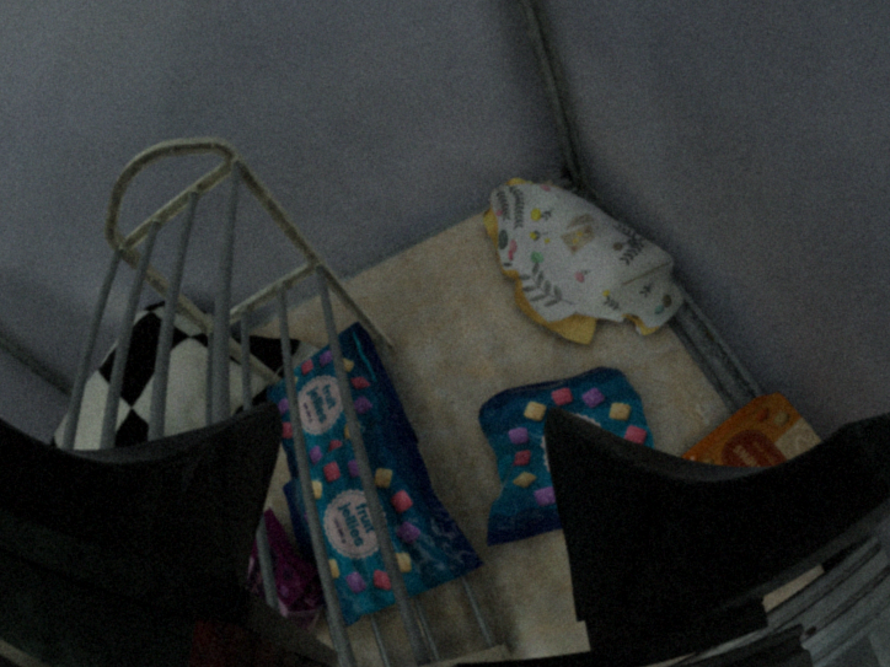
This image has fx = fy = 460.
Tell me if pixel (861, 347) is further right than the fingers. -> Yes
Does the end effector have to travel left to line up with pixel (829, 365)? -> No
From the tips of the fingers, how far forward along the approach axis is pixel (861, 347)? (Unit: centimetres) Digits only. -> 7.7
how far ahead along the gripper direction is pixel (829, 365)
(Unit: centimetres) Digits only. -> 10.3
